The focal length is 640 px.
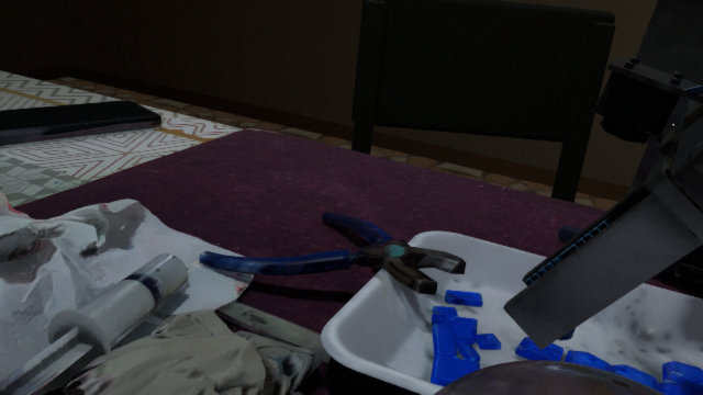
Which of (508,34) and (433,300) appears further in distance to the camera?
(508,34)

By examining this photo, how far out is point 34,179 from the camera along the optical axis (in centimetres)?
47.5

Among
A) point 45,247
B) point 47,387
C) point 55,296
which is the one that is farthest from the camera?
point 45,247

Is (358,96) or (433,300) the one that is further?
(358,96)

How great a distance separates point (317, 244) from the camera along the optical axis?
0.41 m

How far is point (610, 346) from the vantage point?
328mm

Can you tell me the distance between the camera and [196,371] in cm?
23.4

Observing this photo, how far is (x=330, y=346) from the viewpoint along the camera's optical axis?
0.899ft

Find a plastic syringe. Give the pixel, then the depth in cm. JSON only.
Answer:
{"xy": [118, 315], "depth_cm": 27.7}

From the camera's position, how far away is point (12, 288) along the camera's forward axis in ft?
0.96

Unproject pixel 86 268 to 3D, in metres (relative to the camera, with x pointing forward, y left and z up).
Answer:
(0.340, 0.140, -0.037)

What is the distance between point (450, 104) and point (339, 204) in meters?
0.73

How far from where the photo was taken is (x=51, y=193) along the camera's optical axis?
1.489 ft

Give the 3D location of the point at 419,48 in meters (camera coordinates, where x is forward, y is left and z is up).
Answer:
(1.125, -0.118, 0.260)

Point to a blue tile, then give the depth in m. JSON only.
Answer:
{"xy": [464, 300], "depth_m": 0.351}

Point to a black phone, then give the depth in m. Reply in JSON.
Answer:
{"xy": [63, 119], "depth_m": 0.587}

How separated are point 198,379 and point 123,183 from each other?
0.937 ft

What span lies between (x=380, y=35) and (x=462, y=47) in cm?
14.8

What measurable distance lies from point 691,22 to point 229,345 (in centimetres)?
29.2

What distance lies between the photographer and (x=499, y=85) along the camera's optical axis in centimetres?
115.1

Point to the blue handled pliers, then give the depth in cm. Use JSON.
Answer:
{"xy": [411, 258], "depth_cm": 34.1}

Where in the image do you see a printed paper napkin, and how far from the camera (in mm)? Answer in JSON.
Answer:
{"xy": [15, 229], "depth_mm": 300}
